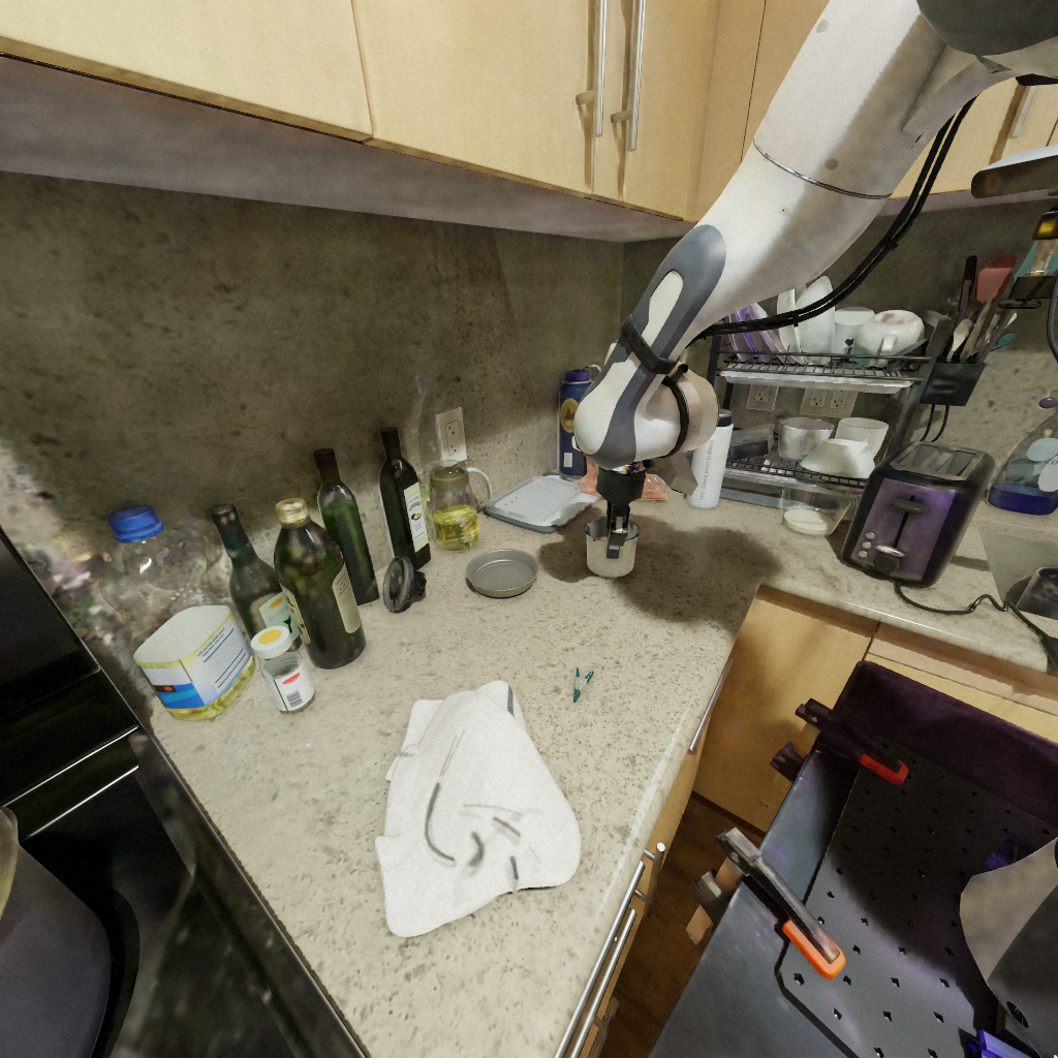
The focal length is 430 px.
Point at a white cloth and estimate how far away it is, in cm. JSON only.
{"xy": [486, 779], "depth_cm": 41.5}
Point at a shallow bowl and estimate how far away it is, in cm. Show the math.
Position in the image: (501, 579)
Edges: (466, 573), (537, 573)
Size in pixels = 537 − 466 = 71 px
Physical size ≈ 12.9 cm
Distance = focal length × physical size / size in pixels = 430 × 12.9 / 71 = 78.1 cm
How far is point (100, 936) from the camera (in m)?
0.308
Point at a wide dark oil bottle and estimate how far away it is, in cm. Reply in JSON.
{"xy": [338, 638], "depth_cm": 60.5}
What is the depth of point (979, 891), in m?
0.335
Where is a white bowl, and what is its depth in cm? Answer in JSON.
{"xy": [833, 455], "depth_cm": 93.6}
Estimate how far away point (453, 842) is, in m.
0.397
